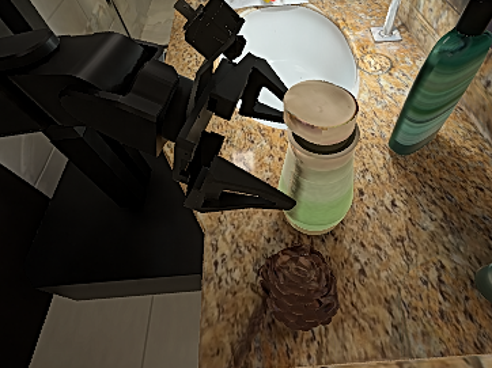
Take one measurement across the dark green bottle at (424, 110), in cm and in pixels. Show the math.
True span ≈ 14.7 cm
Opposite edges: (398, 154), (468, 36)
Apparent span = √((468 - 398)² + (154 - 36)²) = 137 px
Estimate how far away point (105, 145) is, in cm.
74.7
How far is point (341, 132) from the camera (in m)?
0.195
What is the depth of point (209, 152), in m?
0.251
